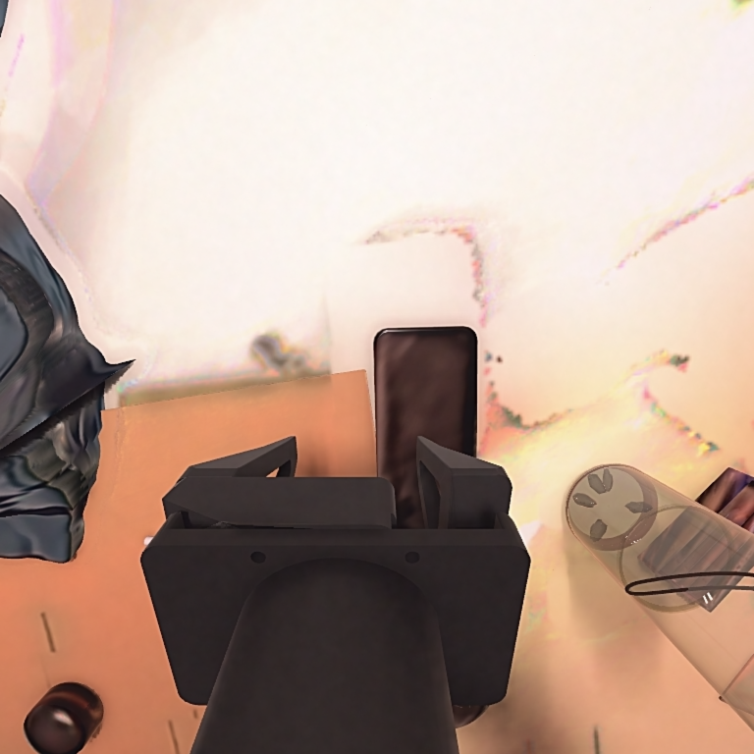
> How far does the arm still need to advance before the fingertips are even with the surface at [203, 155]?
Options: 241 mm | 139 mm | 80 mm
139 mm
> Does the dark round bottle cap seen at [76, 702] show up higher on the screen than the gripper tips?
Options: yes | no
no
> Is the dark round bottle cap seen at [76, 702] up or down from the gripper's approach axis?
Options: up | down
down
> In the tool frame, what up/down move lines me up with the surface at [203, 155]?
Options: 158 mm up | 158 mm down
158 mm up
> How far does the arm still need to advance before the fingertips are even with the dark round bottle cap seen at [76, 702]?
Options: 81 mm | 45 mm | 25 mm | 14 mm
25 mm
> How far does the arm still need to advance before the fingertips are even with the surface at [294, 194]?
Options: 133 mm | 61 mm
133 mm
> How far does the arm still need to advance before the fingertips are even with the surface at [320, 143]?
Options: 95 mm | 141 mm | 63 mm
141 mm
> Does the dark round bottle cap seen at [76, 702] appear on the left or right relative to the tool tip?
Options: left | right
left
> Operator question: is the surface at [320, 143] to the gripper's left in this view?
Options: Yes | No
Yes
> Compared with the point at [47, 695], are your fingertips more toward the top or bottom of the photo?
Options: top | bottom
top
